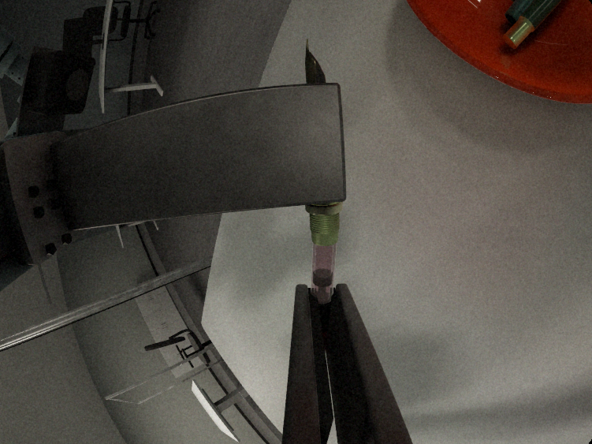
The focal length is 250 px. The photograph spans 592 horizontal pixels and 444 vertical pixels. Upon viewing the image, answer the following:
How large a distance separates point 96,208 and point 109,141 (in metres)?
0.02

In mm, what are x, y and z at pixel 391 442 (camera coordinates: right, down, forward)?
(18, 41, 33)

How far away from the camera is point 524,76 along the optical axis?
74mm

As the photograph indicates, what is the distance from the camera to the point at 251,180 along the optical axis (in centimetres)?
6.0

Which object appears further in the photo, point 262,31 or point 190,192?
point 262,31

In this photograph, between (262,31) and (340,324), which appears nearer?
(340,324)

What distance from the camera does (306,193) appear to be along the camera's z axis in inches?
2.45

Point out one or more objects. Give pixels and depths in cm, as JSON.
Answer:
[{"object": "translucent ink converter", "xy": [325, 277], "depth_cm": 7.9}, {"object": "green pen barrel", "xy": [515, 39], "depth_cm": 7.1}]

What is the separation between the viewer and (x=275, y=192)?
0.06 meters

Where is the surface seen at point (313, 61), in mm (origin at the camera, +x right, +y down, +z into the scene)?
(5, -42, 58)

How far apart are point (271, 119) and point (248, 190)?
18 millimetres

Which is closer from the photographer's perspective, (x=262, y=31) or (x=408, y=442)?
(x=408, y=442)

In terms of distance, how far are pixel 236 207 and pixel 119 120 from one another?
0.04 meters

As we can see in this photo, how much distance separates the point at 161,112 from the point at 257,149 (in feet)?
0.09

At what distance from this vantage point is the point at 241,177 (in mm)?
60

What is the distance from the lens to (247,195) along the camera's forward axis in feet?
0.20

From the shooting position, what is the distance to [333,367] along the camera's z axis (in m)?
0.07

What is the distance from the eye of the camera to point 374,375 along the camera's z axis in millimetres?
50
